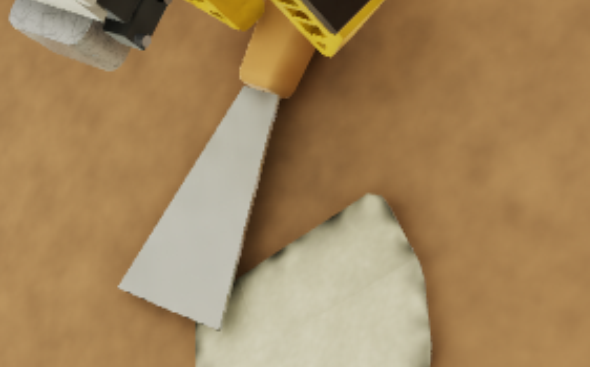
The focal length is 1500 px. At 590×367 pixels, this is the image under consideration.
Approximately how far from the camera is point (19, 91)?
72.9 cm

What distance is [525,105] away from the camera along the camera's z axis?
57.5 centimetres

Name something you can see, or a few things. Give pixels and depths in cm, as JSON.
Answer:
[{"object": "off-white irregular sheet", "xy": [305, 365], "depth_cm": 58.6}, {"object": "putty knife", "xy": [173, 256], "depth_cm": 63.3}]

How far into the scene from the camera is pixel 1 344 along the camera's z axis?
68.3cm

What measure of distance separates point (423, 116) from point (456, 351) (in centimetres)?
9.9

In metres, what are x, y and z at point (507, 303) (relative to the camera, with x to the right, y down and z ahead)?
(0.078, 0.044, 0.552)

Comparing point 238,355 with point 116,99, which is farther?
point 116,99

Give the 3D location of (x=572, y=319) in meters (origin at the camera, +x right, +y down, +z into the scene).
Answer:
(0.099, 0.049, 0.535)

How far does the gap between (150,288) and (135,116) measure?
3.53 inches

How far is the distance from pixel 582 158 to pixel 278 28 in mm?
148

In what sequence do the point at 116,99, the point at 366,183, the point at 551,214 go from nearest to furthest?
1. the point at 551,214
2. the point at 366,183
3. the point at 116,99

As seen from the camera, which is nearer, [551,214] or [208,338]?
[551,214]

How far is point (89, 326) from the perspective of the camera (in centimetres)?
65.8

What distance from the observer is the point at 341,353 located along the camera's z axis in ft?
1.898

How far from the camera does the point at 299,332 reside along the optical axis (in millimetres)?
593

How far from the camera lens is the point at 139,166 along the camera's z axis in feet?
2.205

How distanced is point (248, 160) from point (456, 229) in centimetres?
10.1

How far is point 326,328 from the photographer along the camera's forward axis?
1.923ft
